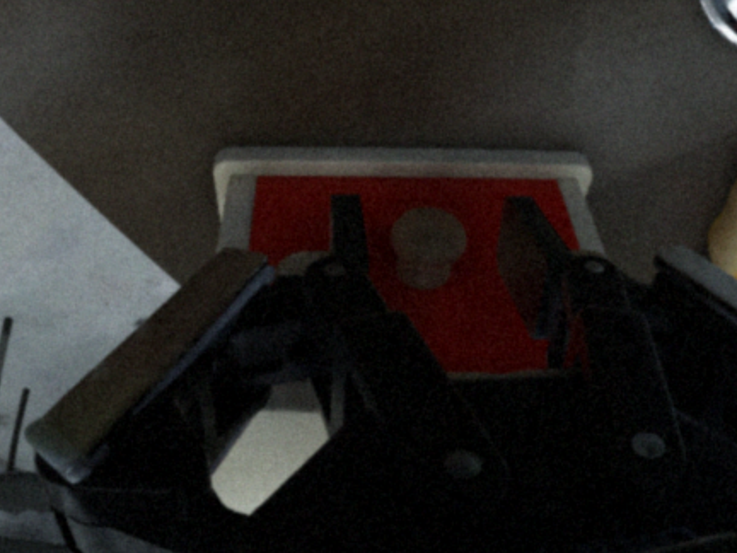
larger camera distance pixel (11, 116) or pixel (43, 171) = pixel (43, 171)
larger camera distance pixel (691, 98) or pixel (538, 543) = pixel (691, 98)
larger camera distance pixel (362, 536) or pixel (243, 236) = pixel (243, 236)
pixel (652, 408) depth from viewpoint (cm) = 8.5
